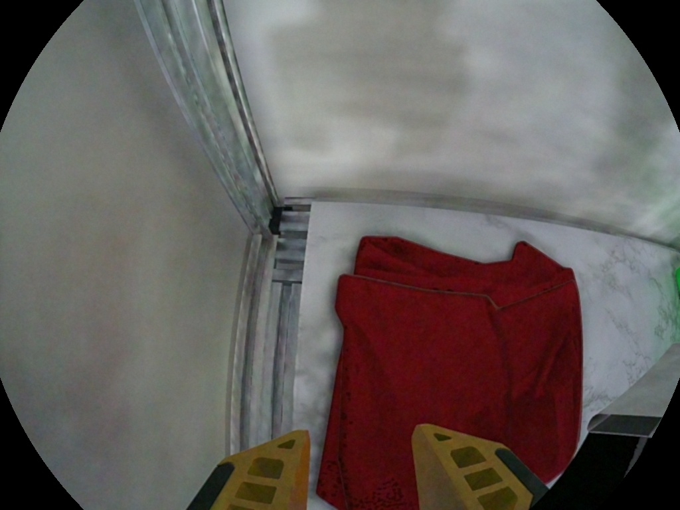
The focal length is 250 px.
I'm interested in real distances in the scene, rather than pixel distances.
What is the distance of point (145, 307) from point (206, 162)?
0.365 feet

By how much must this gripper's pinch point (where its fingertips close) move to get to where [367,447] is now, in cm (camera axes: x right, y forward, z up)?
(0.9, 4.7, -5.9)

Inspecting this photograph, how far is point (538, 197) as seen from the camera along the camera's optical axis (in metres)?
0.206

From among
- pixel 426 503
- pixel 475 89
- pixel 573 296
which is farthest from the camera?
pixel 573 296

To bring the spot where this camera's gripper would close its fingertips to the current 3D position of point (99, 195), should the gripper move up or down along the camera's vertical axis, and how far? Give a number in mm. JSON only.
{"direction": "up", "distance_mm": 99}

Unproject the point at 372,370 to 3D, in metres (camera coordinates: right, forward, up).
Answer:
(0.022, 0.159, -0.080)

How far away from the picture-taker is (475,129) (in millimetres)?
150

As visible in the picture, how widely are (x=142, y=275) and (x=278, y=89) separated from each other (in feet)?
0.448

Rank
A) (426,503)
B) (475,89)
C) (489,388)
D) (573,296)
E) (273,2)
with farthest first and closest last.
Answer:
(573,296), (489,388), (475,89), (273,2), (426,503)

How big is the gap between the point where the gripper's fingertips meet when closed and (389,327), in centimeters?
9.0

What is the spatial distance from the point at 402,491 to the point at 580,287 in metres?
0.271

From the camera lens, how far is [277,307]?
0.202 metres

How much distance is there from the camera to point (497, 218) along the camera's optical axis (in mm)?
217

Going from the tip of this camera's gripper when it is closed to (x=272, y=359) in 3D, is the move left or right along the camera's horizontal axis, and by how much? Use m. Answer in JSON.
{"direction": "left", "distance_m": 0.064}

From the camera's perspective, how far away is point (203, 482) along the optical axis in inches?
4.60

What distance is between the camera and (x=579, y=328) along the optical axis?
162 mm

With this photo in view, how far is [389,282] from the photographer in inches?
7.30

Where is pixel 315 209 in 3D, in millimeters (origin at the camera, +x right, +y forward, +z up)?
(-22, 219, 41)

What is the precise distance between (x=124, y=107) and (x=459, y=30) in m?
0.175

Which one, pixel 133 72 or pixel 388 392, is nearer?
pixel 133 72

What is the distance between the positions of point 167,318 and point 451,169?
0.787 feet

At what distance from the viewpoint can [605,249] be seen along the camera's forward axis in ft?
0.672

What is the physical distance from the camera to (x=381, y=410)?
147 millimetres

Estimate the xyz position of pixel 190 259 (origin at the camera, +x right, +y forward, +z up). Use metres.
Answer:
(-0.101, 0.148, -0.003)

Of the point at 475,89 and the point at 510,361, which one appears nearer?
the point at 475,89

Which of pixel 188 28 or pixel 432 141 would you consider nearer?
pixel 188 28

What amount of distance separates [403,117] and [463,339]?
0.167m
